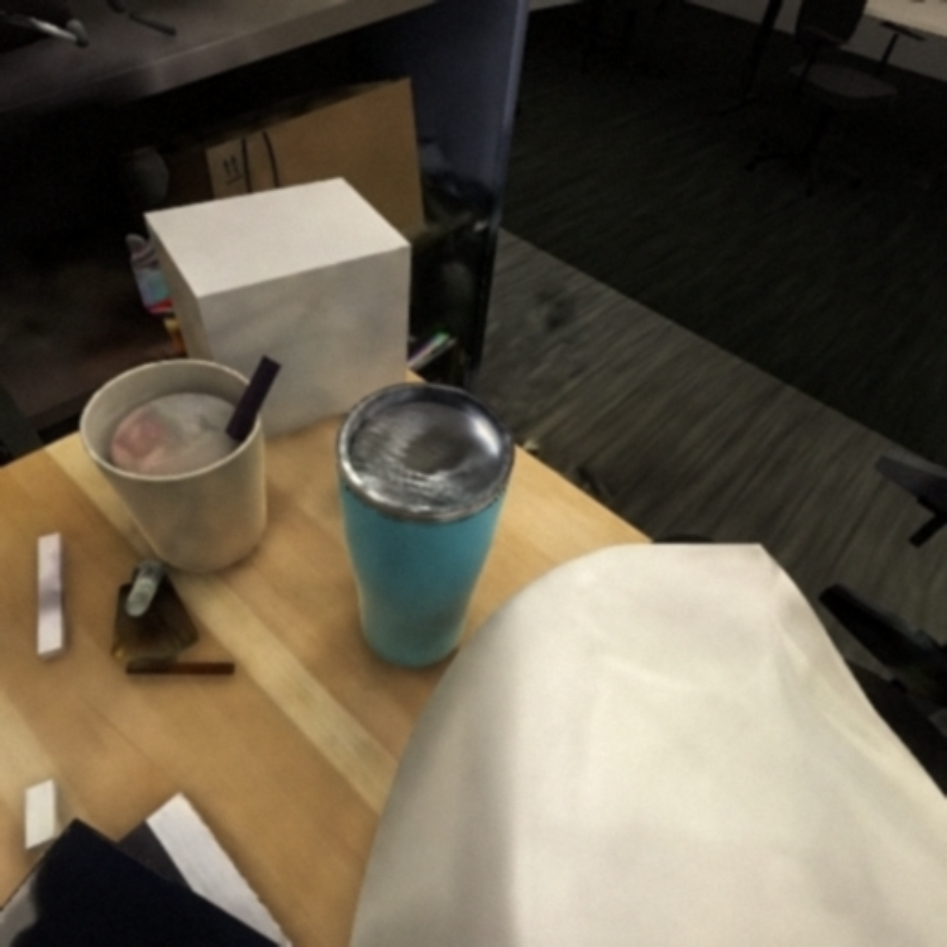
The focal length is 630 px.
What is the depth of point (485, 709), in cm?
27.2
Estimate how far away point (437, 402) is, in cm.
33.3
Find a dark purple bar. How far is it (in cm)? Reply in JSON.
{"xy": [267, 368], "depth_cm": 37.6}
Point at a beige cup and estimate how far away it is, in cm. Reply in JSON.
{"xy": [233, 491], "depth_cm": 38.4}
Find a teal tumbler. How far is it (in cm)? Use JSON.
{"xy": [409, 594], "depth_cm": 32.8}
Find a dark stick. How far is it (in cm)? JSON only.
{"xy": [139, 668], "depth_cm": 38.8}
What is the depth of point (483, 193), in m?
1.266
